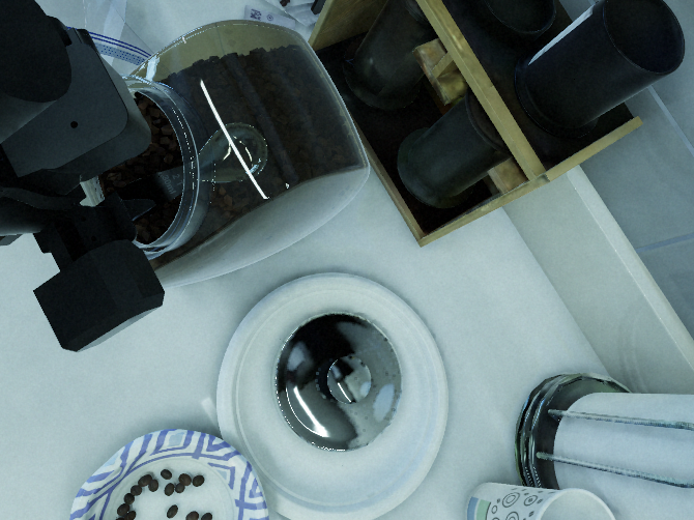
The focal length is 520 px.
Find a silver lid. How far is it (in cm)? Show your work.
Pixel: (349, 388)
Edges: (336, 312), (336, 452)
Size in the image = 452 - 312 = 140 px
Actual size ≈ 12.7 cm
Distance = focal length × actual size / size in the image = 520 × 12.7 / 140 = 47.2 cm
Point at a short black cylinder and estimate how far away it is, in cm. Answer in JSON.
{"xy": [531, 10], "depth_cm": 42.7}
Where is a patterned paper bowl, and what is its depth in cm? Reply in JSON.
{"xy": [219, 490], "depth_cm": 44.8}
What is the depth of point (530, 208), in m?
0.579
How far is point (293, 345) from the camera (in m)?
0.483
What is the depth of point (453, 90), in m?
0.437
